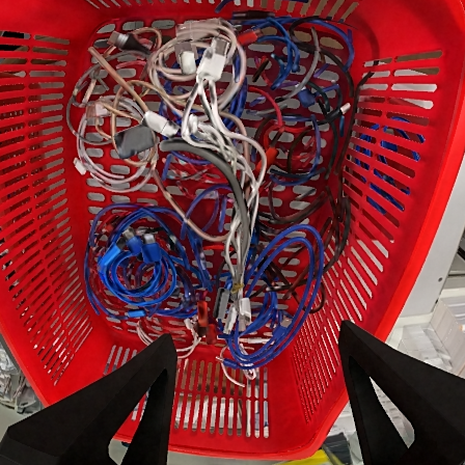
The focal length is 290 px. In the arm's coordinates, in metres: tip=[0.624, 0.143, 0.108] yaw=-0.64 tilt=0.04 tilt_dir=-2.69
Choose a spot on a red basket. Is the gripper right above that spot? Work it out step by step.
Red basket: pixel (400, 11)
Spot straight below the gripper: (256, 205)
Gap right in the image ≈ 0.086 m
Gap up in the image ≈ 0.146 m
Image right, in the arm's axes = (cos(yaw), sin(yaw)) = (cos(-0.64), sin(-0.64)) = (0.802, -0.597)
Image up, in the arm's axes = (-sin(yaw), cos(yaw)) = (0.597, 0.802)
Move = gap right × image right + gap up × image up = 0.086 × (0.802, -0.597) + 0.146 × (0.597, 0.802) = (0.156, 0.066) m
Target = tip + move = (0.624, 0.143) + (0.156, 0.066) = (0.780, 0.209) m
Distance to move = √(0.156² + 0.066²) = 0.169 m
Lined up (within 0.02 m)? 0.169 ≥ 0.02, so no
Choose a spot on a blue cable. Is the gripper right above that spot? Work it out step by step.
Blue cable: pixel (146, 249)
Spot straight below the gripper: (256, 205)
Gap right in the image ≈ -0.074 m
Gap up in the image ≈ 0.000 m
Image right, in the arm's axes = (cos(yaw), sin(yaw)) = (cos(-0.64), sin(-0.64)) = (0.802, -0.597)
Image up, in the arm's axes = (-sin(yaw), cos(yaw)) = (0.597, 0.802)
Move = gap right × image right + gap up × image up = -0.074 × (0.802, -0.597) + 0.000 × (0.597, 0.802) = (-0.059, 0.044) m
Target = tip + move = (0.624, 0.143) + (-0.059, 0.044) = (0.565, 0.187) m
Distance to move = √((-0.059)² + 0.044²) = 0.074 m
Lined up (within 0.02 m)? 0.074 ≥ 0.02, so no
